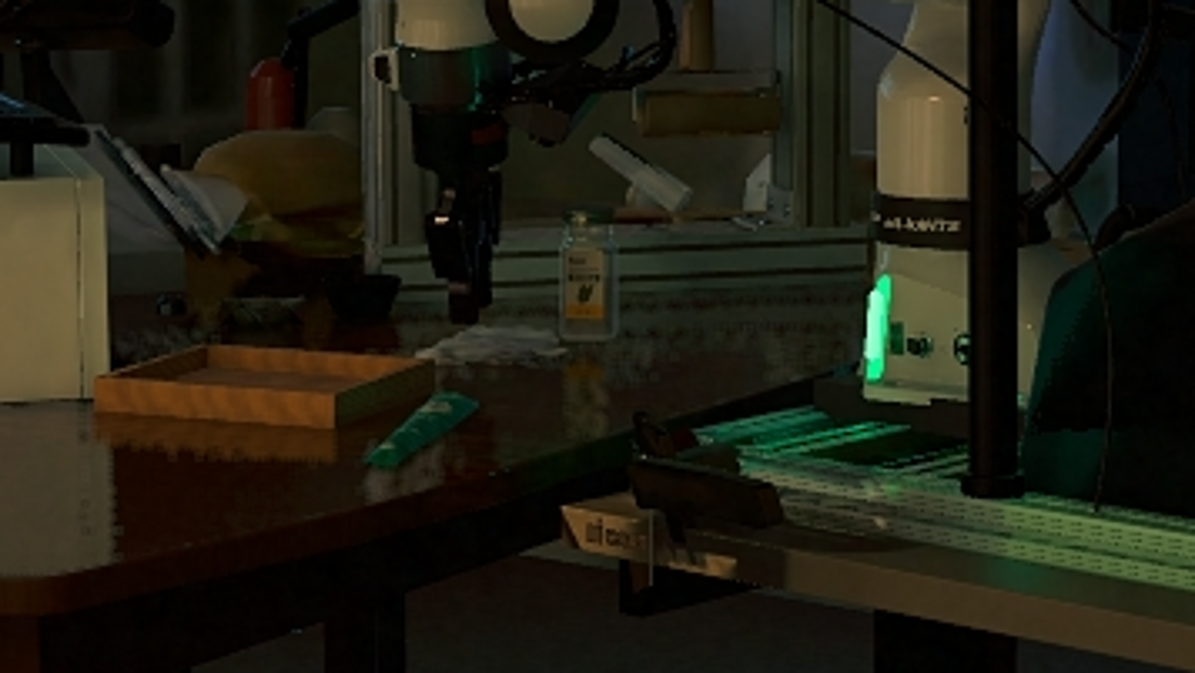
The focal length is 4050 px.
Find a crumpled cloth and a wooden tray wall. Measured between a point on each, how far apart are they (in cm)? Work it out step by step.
Crumpled cloth: at (463, 346), depth ≈ 323.5 cm
Wooden tray wall: at (212, 406), depth ≈ 297.6 cm
Offset across the image ≈ 18.6 cm
Depth offset = 323.5 − 297.6 = 25.9 cm
Total distance = √(offset across the image² + depth offset²) = √(18.6² + 25.9²) = 31.9 cm
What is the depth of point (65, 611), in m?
2.460
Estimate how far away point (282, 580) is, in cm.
276.5
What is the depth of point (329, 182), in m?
3.879
